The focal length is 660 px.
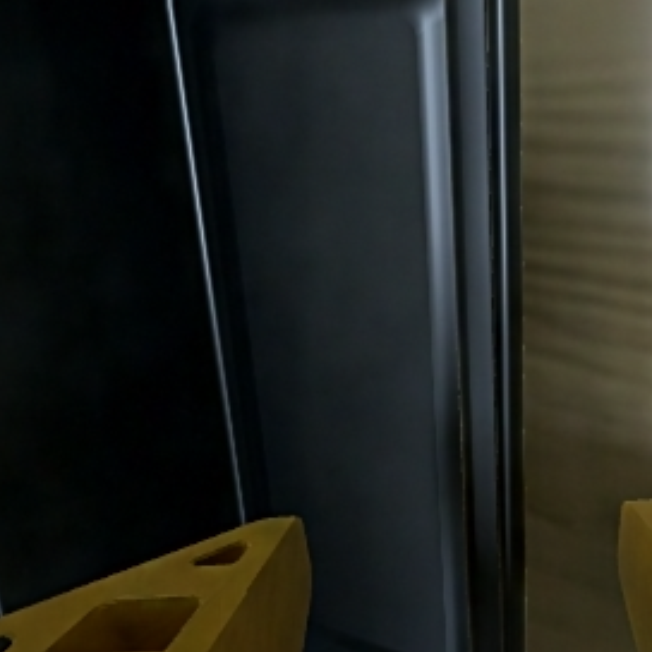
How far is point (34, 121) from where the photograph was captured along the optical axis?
0.146 m

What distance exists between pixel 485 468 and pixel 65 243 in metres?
0.113

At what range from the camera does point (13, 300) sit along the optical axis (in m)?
0.151

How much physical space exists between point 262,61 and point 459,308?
0.092m

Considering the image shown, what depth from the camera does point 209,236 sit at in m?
0.168

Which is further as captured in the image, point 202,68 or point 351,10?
point 202,68

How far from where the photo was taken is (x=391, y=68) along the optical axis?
122 mm

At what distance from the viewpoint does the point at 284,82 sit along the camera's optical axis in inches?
5.46

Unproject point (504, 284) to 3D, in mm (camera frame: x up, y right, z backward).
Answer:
(4, 18, -63)

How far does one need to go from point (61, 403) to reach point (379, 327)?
0.240 ft

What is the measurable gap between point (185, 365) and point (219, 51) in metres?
0.076

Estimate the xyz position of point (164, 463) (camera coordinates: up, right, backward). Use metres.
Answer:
(-0.034, -0.037, -0.178)

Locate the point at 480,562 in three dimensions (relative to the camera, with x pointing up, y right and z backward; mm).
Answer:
(-28, 20, -78)

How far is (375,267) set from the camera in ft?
0.453

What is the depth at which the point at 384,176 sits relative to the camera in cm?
13.0

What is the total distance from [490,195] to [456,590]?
0.115 metres

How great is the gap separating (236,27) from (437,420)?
0.094 m

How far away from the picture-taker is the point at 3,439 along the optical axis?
15.6 cm

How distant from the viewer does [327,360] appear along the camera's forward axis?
0.154 metres
